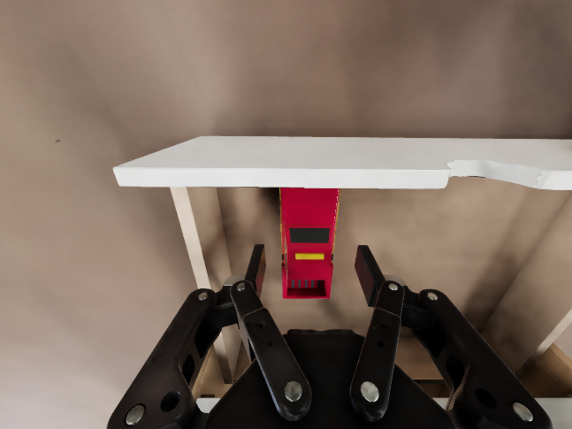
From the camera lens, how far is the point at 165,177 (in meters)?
0.09

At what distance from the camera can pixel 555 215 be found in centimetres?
18.4

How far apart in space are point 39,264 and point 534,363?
1.789 ft

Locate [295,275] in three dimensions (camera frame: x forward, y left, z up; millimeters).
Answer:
(169, -9, -48)

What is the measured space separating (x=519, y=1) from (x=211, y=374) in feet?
1.23

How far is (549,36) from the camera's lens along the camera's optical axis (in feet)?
0.50

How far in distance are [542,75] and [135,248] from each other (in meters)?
0.40

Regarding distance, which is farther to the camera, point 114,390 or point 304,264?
point 114,390

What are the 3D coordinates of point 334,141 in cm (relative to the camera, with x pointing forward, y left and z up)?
(15.3, -3.5, 4.9)

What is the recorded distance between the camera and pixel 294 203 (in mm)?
163

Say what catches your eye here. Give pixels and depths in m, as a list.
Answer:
- red toy car (300, 247): 0.158 m

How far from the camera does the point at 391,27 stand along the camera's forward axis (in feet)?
0.51

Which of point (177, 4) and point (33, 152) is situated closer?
point (177, 4)

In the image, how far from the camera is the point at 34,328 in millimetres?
319

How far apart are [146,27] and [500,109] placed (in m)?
0.28

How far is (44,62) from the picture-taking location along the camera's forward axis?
178 millimetres

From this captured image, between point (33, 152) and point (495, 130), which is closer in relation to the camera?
point (495, 130)

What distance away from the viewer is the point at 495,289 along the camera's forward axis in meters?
0.22
